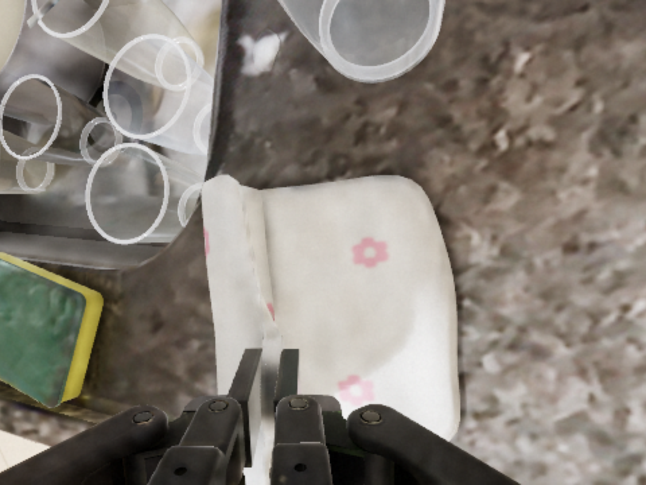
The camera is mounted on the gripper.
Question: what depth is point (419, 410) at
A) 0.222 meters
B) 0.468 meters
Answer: A

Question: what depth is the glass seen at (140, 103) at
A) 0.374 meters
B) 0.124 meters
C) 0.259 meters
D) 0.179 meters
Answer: A

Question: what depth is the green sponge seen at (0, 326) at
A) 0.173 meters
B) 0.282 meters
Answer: B

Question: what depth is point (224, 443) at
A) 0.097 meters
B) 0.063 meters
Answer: A

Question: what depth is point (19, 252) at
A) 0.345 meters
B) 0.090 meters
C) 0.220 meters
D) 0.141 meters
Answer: A

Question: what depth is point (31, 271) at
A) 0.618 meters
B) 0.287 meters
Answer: B

